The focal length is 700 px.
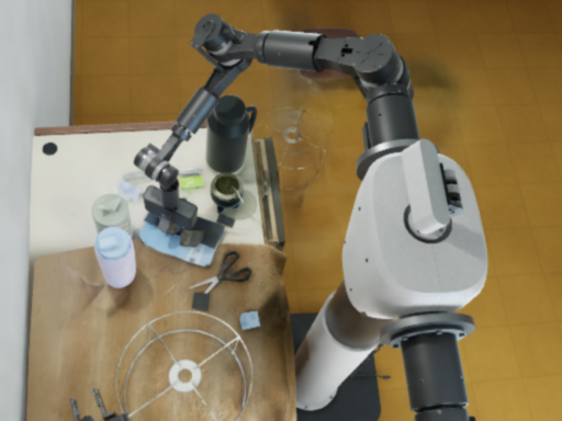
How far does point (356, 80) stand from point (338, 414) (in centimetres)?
139.3

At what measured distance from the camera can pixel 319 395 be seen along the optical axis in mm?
2320

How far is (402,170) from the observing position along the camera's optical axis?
1.310 metres

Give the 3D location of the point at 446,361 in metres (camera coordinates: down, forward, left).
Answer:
(0.264, 1.217, -0.289)

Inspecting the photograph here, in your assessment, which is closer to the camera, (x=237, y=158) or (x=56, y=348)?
(x=56, y=348)

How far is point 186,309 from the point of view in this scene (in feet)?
6.230

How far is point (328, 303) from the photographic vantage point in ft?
6.031

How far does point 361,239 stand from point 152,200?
2.376 ft

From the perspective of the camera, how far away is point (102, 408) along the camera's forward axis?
145.3 cm

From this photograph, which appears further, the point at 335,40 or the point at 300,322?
the point at 300,322

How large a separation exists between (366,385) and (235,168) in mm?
1021

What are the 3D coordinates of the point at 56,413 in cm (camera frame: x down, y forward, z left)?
(51.1, 174.5, 56.4)

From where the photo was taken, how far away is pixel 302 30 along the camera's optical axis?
3212 millimetres

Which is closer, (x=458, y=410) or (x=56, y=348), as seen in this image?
(x=458, y=410)

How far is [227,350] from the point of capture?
6.119 ft

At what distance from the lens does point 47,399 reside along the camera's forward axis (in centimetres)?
175.7

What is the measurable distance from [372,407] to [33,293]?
4.233 ft

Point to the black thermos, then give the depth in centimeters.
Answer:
[218, 158], 198.9 centimeters
